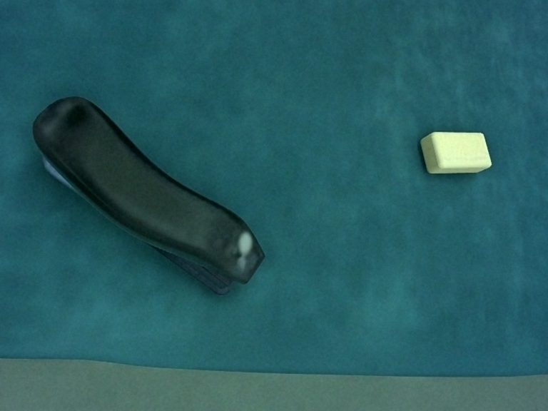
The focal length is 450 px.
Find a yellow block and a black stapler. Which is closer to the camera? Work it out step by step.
Yellow block: at (467, 150), depth ≈ 29.4 cm
Black stapler: at (85, 160), depth ≈ 18.0 cm
Compare the depths: 18.0 < 29.4
Closer: black stapler
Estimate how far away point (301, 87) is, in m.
0.283
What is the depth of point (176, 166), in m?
0.244
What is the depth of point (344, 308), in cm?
25.5
